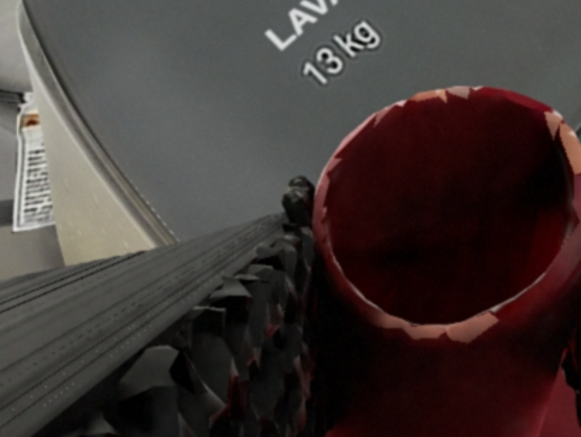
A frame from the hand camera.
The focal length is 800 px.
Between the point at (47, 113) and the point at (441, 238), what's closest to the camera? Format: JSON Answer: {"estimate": "point at (441, 238)"}
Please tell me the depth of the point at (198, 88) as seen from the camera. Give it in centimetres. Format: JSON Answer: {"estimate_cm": 25.8}
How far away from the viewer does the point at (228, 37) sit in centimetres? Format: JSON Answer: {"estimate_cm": 26.4}
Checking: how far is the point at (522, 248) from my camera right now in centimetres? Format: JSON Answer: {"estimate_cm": 8.5}
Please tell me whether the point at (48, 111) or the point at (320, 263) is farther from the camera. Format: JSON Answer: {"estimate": "point at (48, 111)"}
